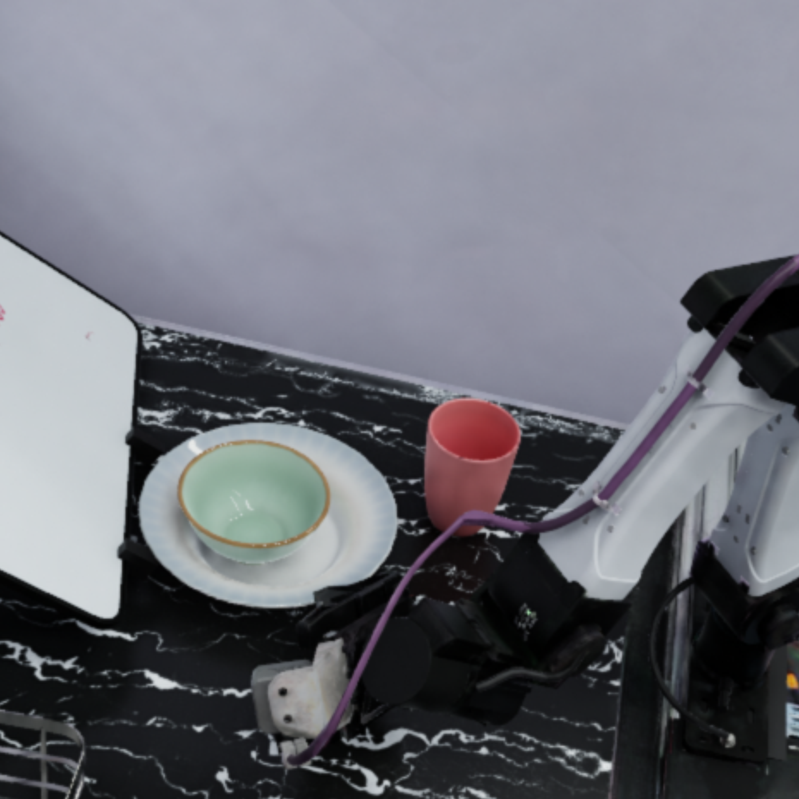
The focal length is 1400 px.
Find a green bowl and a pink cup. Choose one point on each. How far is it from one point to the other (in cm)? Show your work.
Green bowl: pixel (244, 494), depth ≈ 118.7 cm
Pink cup: pixel (471, 480), depth ≈ 116.7 cm
Gap in the image plane ≈ 19.3 cm
Depth gap = 118.7 - 116.7 = 2.0 cm
Distance = √(gap in the image plane² + depth gap²) = √(19.3² + 2.0²) = 19.4 cm
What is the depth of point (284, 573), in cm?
116.8
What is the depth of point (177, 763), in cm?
103.6
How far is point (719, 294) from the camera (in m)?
0.836
